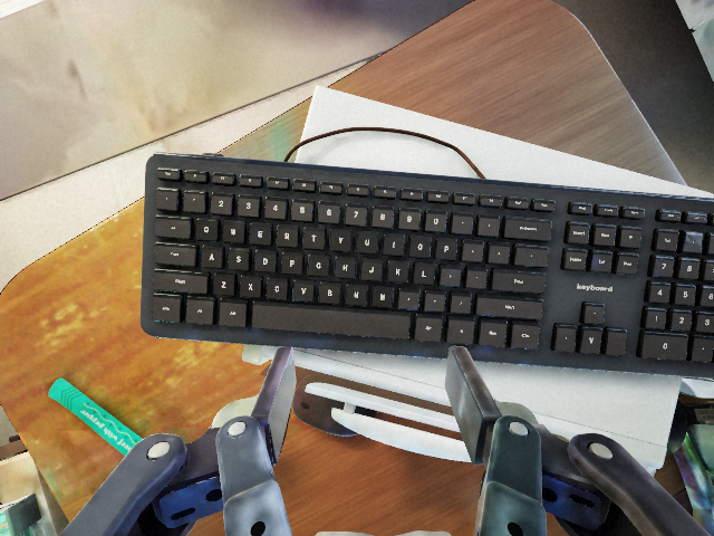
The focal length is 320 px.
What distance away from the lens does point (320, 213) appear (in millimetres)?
227

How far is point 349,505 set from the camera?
1.474 feet

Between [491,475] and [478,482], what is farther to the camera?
[478,482]

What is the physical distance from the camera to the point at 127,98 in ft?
4.000

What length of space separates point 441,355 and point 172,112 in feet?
4.633

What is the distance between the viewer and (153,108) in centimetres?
121.9

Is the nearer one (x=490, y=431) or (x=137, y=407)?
(x=490, y=431)

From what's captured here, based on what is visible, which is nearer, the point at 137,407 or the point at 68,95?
the point at 137,407

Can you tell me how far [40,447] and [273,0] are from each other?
152.0 cm

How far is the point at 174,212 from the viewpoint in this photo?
23.0cm

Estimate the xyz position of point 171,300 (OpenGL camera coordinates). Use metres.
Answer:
(-0.135, -0.024, -0.231)

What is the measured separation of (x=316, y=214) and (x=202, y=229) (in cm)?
8.2

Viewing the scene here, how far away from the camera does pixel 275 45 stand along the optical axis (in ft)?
4.047

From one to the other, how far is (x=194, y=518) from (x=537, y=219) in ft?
0.818

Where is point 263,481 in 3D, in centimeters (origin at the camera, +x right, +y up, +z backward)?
(-2.2, -5.0, -7.4)

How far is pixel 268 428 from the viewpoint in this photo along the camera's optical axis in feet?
0.318

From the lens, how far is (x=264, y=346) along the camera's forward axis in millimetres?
251
